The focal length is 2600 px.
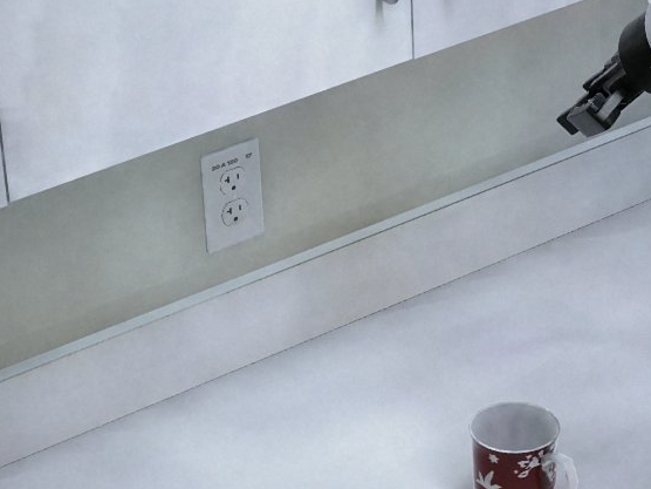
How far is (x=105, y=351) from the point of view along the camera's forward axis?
2790 millimetres

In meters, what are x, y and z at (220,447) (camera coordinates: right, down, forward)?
(-0.112, 0.217, 2.778)

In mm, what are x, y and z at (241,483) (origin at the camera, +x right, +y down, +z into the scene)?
(-88, 250, 2716)

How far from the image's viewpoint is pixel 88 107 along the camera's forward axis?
227.3cm

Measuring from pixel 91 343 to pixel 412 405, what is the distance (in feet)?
1.168

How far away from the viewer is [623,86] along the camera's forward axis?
228.2 centimetres

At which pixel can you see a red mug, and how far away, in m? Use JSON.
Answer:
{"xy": [530, 479], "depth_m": 2.601}

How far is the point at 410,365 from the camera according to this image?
9.537 feet

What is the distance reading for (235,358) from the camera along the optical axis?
290.7 cm

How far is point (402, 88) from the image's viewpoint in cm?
294.3

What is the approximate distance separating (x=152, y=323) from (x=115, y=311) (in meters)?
0.042

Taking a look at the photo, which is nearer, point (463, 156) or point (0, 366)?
point (0, 366)

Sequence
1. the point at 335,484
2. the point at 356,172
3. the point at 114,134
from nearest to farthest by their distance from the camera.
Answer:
the point at 114,134
the point at 335,484
the point at 356,172

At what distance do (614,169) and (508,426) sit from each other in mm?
593

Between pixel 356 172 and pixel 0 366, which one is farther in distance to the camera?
pixel 356 172

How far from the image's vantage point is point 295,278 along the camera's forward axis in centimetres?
291.6

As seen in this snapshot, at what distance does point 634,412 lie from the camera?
2802 mm

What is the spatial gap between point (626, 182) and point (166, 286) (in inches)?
25.79
